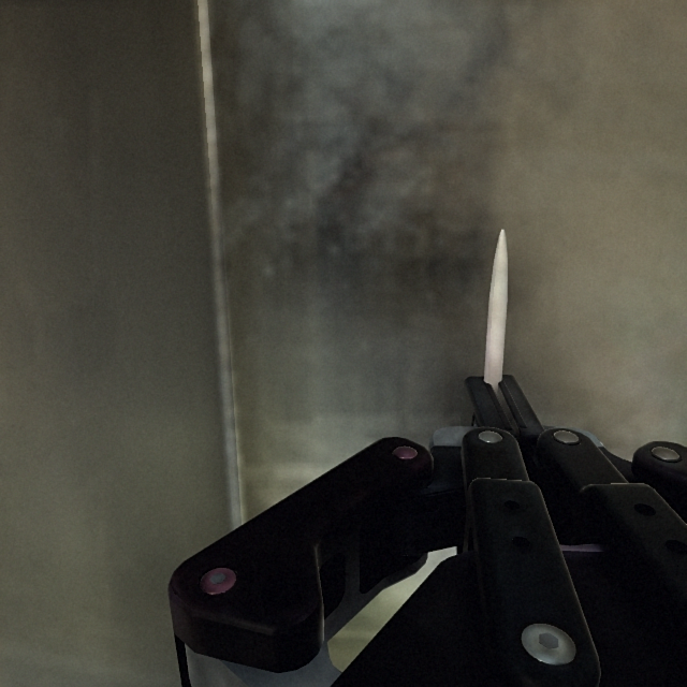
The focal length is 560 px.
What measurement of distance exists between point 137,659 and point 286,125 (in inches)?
6.58

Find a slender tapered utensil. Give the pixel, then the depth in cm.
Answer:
(495,342), 15.3 cm

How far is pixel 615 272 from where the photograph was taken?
0.675 feet

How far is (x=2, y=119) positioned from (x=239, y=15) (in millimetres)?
118

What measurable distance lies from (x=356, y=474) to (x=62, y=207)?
76mm

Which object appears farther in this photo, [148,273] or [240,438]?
[240,438]

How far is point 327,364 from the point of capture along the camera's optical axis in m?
0.222

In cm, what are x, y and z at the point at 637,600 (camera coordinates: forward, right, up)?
(8.2, 4.3, -3.7)

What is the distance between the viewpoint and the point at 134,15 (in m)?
0.136

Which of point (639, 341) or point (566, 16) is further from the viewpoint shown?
point (639, 341)

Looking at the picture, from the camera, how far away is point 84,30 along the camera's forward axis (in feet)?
0.369

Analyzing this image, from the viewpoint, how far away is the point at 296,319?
0.216 metres

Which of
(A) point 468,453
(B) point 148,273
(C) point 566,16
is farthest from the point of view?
(C) point 566,16

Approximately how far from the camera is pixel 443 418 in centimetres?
22.9

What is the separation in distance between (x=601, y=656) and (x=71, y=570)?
0.097 m

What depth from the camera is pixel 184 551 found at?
184mm

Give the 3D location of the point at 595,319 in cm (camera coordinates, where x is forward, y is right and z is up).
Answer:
(21.2, 9.5, 0.9)

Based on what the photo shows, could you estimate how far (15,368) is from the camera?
0.307 ft
